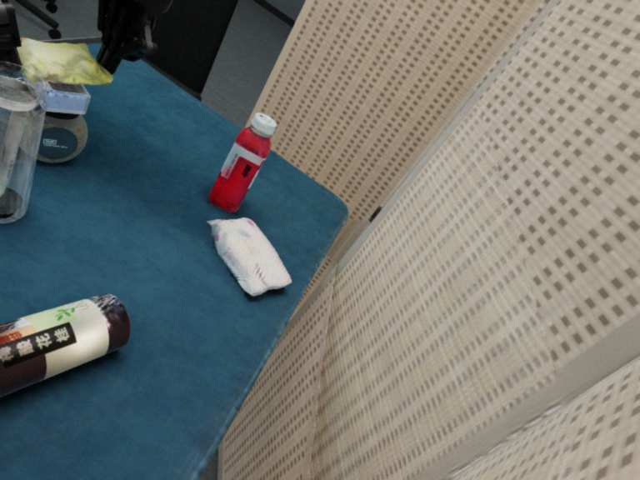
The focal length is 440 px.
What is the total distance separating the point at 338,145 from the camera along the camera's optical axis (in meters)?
1.36

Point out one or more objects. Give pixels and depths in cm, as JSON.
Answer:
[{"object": "red juice bottle", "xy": [236, 167], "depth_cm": 75.1}, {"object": "dark brown drink bottle", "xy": [22, 342], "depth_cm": 39.6}]

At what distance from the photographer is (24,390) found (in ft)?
1.40

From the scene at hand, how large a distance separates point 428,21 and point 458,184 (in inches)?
26.77

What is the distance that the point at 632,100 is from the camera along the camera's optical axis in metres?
0.46

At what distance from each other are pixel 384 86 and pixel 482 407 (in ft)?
3.17

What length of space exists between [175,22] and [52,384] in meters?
1.53

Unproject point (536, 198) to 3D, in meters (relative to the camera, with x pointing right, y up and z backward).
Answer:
(0.264, 0.050, -0.534)

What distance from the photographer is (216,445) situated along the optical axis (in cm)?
48.5

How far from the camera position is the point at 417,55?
1.18m

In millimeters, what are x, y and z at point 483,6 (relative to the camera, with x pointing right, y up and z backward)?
(403, 575, -1076)

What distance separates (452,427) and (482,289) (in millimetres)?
177

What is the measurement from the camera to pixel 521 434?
1.474 feet

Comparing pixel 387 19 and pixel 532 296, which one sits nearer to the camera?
pixel 532 296

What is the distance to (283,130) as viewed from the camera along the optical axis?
143.9 centimetres

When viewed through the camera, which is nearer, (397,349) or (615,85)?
(615,85)

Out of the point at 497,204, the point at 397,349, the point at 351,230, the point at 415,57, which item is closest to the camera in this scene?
the point at 497,204

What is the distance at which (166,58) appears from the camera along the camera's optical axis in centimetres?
169.0
